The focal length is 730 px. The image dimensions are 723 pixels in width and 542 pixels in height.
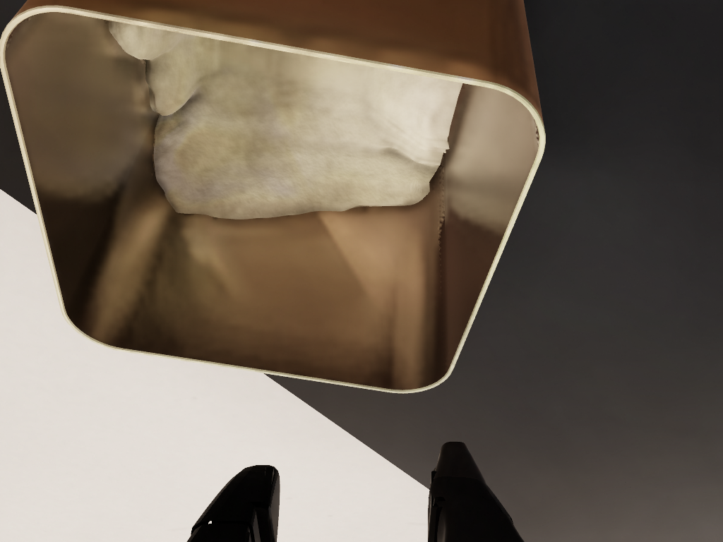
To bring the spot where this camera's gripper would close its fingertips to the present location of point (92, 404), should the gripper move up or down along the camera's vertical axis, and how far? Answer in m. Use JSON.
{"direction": "down", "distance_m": 0.026}

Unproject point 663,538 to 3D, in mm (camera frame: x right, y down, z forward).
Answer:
(152, 134, 369)

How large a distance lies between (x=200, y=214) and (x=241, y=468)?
0.21 metres

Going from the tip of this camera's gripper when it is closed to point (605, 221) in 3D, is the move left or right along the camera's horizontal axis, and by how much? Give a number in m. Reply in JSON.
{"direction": "right", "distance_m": 0.072}

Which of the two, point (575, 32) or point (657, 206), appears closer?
point (575, 32)

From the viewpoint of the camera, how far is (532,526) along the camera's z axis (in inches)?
14.52

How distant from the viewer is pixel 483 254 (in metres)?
0.13

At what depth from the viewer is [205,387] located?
0.988ft

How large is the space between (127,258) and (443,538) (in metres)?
0.09

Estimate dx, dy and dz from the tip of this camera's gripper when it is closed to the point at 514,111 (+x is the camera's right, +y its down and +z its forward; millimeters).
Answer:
(25, -58, 8)

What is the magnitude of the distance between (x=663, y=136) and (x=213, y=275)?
0.405 feet

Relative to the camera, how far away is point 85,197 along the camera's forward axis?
14.0cm

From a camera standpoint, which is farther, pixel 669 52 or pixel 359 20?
pixel 669 52

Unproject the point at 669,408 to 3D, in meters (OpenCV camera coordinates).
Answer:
(0.120, 0.054, 0.286)

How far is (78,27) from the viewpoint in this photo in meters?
0.12

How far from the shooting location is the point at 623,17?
0.17m

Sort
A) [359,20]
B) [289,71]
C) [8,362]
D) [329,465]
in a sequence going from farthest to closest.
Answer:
[329,465] → [8,362] → [289,71] → [359,20]

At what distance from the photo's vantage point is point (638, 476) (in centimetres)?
32.6

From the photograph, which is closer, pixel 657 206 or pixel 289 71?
pixel 289 71

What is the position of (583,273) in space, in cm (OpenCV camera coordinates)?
(7.1, 0.1, 23.5)

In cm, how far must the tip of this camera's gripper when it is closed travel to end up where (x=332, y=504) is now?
27.3

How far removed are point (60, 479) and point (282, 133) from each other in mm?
268

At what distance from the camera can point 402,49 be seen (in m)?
0.10

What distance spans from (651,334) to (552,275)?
47 millimetres

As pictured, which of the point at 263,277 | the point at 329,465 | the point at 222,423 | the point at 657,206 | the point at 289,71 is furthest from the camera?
the point at 329,465

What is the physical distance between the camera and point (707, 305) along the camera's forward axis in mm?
242

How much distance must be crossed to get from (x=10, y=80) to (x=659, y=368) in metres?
0.24
